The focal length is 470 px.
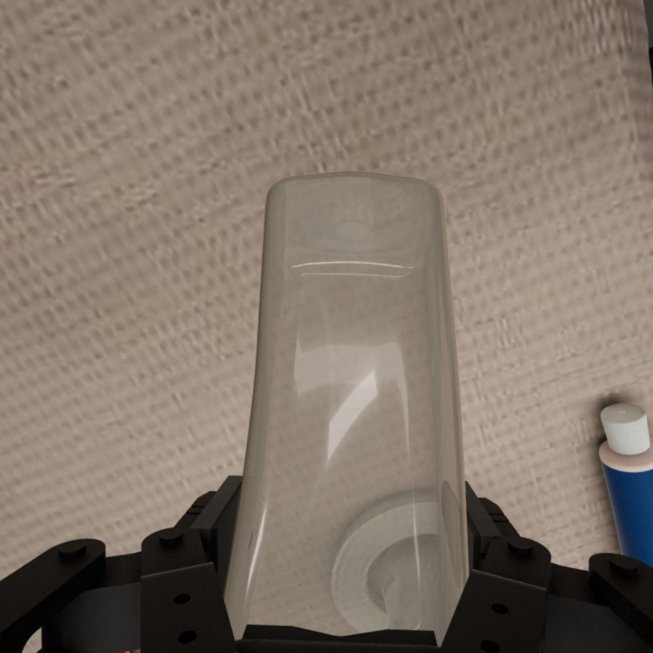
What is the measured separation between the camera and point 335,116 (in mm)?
253

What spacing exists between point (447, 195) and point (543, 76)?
7.8 centimetres

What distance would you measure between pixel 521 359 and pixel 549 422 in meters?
0.051

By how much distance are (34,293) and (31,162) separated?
0.075 m

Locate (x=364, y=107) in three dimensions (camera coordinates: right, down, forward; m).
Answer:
(0.021, -0.119, 0.252)

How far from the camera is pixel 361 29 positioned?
0.241 m

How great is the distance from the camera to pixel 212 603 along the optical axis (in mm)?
73

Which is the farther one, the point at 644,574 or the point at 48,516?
the point at 48,516

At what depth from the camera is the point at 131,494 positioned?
324mm

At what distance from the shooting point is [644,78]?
0.818ft

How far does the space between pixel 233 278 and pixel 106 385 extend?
10.9cm

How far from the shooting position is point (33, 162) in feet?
0.857

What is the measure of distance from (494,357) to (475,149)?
126mm

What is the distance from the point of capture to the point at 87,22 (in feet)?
0.792

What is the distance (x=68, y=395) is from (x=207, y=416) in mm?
88

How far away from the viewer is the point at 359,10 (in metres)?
0.239

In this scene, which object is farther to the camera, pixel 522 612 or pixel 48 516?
pixel 48 516

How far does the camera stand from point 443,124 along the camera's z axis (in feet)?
0.834

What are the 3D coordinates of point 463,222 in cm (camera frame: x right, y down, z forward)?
(8.0, -6.1, 27.0)

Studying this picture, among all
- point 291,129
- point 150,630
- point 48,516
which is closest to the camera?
point 150,630

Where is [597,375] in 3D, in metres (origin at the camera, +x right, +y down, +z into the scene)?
(0.176, 0.032, 0.297)

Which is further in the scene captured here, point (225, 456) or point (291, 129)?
point (225, 456)

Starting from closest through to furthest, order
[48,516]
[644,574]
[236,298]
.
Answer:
[644,574], [236,298], [48,516]
